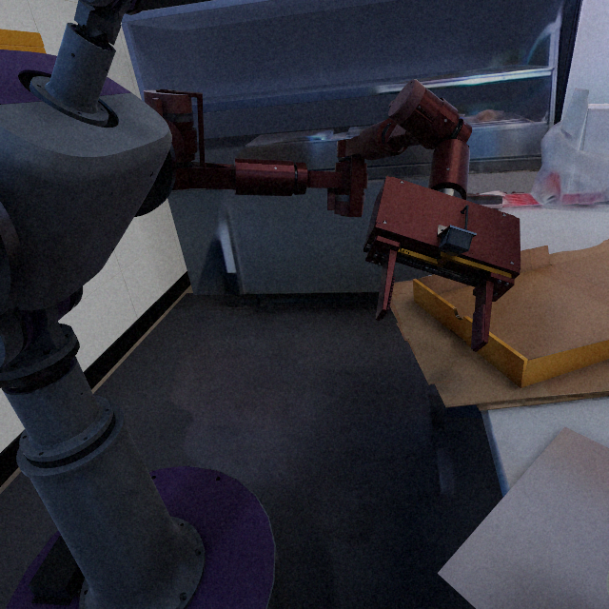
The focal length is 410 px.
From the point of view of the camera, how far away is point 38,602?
840 mm

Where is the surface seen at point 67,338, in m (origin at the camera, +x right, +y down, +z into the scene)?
(-0.345, 0.049, 0.595)

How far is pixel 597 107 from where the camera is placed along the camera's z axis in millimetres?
1036

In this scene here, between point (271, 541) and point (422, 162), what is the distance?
161.9 centimetres

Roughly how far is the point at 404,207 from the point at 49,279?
0.383 m

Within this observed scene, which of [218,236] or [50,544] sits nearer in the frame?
[50,544]

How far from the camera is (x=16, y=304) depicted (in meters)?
0.438

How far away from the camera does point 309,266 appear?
86.79 inches

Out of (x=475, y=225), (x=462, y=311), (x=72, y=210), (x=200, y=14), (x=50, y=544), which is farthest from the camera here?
(x=200, y=14)

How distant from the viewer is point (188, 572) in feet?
2.761

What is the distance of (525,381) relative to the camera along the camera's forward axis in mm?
484

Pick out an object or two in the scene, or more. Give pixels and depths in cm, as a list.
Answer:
- flat brown cardboard boxes (571, 383): 48.7 cm

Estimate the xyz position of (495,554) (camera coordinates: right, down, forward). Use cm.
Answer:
(15.4, 20.1, 33.0)

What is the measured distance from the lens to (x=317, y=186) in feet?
2.861

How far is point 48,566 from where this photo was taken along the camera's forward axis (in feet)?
2.841

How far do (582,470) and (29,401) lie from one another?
67.3cm

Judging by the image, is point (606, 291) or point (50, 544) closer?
point (606, 291)

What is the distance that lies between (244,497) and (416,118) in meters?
0.912
